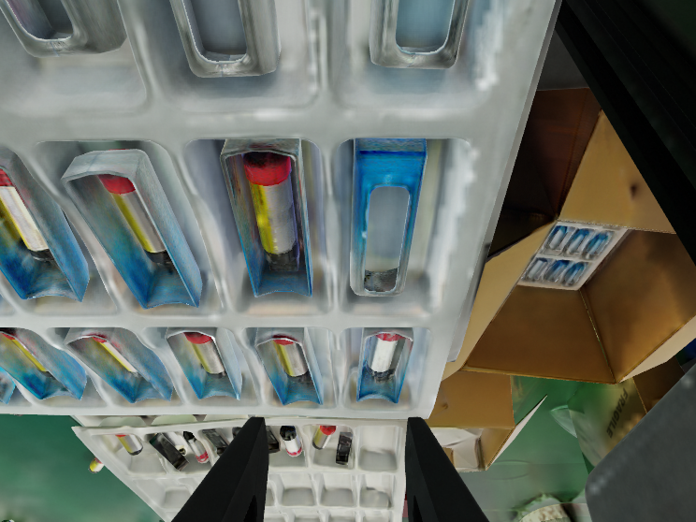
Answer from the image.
- Estimate the distance between the camera and pixel (x=569, y=326).
- Roughly 48.6 inches.
- What is the distance between the camera and pixel (x=205, y=293)?
- Roughly 9.4 inches.
- Let me know the depth of pixel (x=579, y=326).
- Roughly 48.7 inches.
- Give me the range from the camera to the plastic case @ (x=411, y=154).
- Roughly 6.7 inches.
- From where this photo was taken, how far away is pixel (x=123, y=240)?
- Roughly 8.2 inches.
- What is the distance between the camera and pixel (x=296, y=18)?
- Roughly 5.8 inches.
- is pixel (x=10, y=85) more distant from the lens than pixel (x=640, y=268)
- No.
